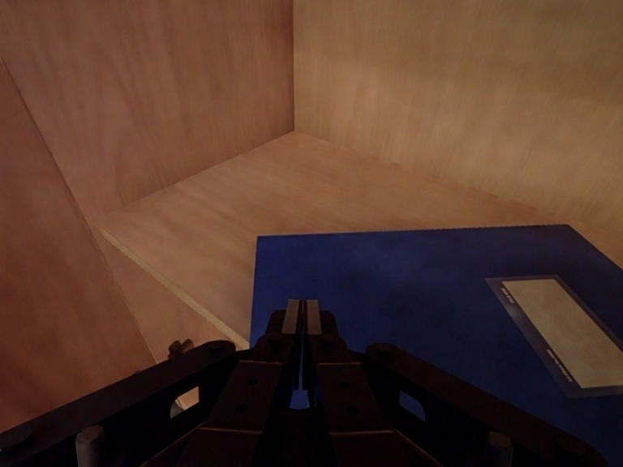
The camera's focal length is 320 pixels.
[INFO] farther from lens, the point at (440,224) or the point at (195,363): the point at (440,224)
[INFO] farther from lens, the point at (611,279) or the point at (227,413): the point at (611,279)
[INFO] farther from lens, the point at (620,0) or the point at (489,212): the point at (489,212)
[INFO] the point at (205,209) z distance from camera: 401 millimetres
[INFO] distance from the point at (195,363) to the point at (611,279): 332 millimetres
